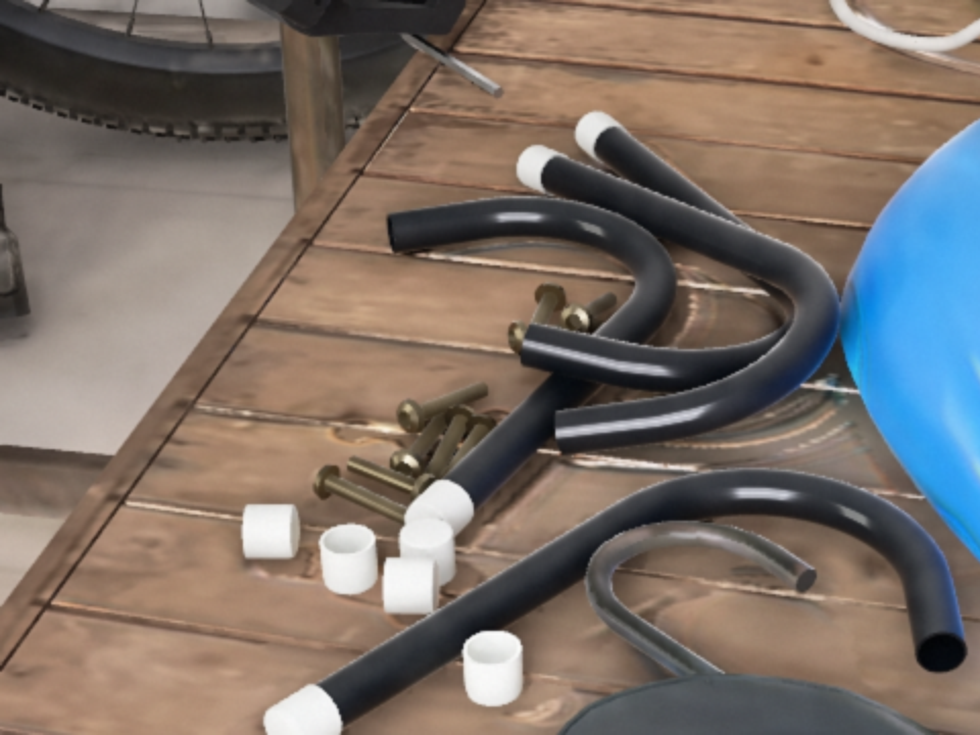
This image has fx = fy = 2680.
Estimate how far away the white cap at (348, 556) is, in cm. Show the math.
True size ≈ 1.9 cm
Opposite edges: (345, 525), (352, 593)
Size in the image = √((352 − 345)² + (593 − 525)²) = 68 px
Depth = focal length × true size / size in the image = 2680 × 1.9 / 68 = 74.9 cm
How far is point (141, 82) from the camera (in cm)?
163.2
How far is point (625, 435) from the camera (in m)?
0.743
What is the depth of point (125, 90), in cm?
163.2
